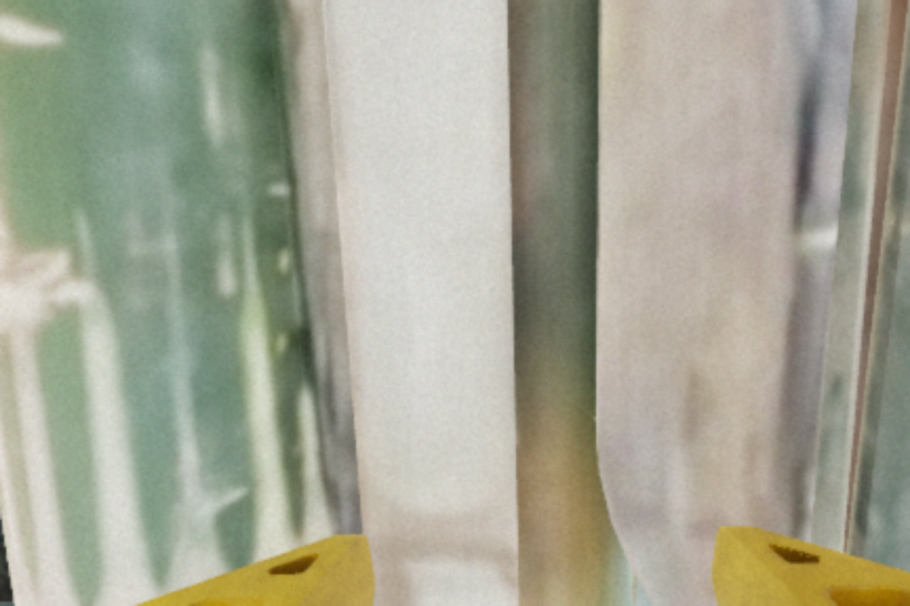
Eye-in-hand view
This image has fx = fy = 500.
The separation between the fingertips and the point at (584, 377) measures 5.5 cm.
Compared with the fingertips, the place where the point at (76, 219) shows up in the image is higher.
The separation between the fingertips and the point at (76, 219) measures 11.6 cm.
